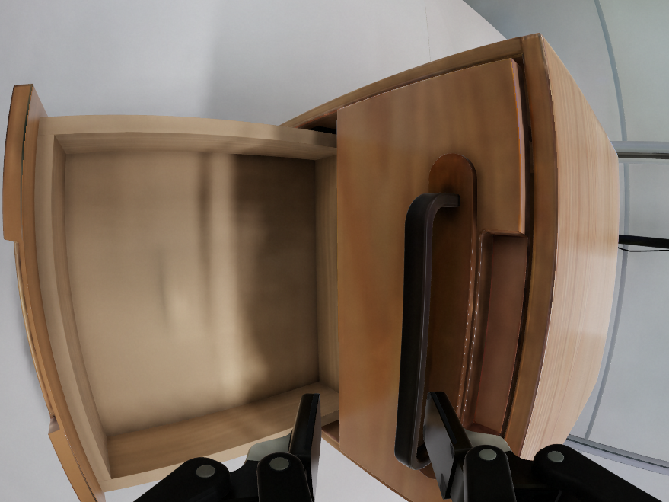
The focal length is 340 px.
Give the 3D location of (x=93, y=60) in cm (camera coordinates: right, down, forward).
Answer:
(-26.0, -20.8, 26.0)

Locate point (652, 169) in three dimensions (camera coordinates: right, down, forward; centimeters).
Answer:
(90.8, -25.0, 64.5)

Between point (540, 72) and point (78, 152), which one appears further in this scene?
point (78, 152)

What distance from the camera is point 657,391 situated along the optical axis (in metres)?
0.642

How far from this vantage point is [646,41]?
55.7 cm

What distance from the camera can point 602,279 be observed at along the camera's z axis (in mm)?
259

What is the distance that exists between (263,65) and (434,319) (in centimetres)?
37.2

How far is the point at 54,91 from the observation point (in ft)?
0.787

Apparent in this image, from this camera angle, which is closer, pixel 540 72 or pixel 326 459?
pixel 540 72

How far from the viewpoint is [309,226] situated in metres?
0.368

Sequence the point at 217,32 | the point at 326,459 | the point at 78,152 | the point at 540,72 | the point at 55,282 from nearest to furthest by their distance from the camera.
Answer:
the point at 540,72
the point at 55,282
the point at 78,152
the point at 217,32
the point at 326,459

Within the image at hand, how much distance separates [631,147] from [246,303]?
3.558ft

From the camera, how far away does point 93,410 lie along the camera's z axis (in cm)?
21.8

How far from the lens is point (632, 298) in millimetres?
734

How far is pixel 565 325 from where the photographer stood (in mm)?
167

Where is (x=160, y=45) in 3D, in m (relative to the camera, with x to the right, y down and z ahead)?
(-0.200, -0.236, 0.303)

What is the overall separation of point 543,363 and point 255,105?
39.5cm

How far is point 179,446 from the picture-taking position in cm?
24.7

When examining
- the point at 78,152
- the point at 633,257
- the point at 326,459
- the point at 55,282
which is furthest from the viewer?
the point at 633,257

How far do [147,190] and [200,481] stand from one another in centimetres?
26.3

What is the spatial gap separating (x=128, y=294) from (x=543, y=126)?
32.4 centimetres

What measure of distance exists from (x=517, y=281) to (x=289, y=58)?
40.1cm

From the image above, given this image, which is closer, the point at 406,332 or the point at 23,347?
the point at 406,332
